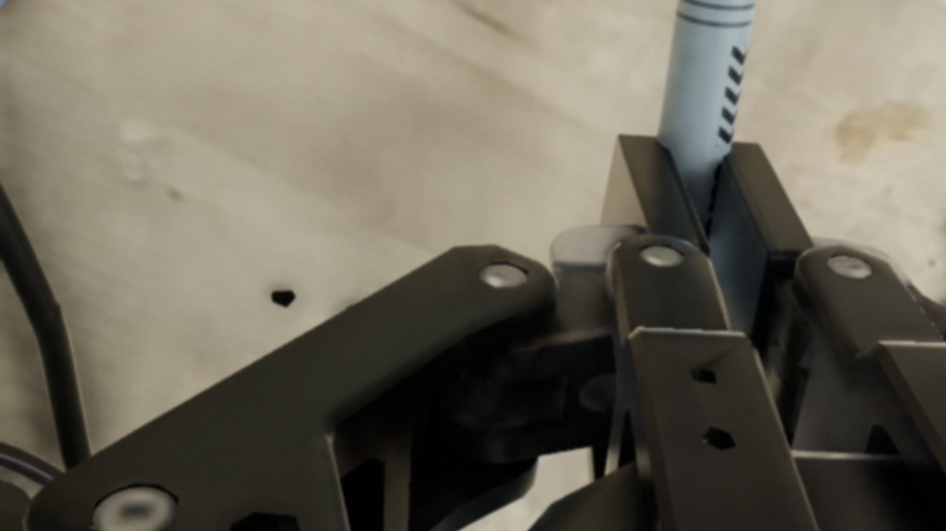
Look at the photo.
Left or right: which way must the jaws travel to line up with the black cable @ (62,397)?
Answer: Left.
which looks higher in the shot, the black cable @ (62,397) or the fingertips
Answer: The fingertips.
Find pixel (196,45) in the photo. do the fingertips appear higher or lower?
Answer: Lower.
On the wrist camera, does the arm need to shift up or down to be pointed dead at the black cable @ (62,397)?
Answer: Down.
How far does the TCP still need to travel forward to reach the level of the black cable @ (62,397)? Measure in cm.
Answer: 3.1 cm.
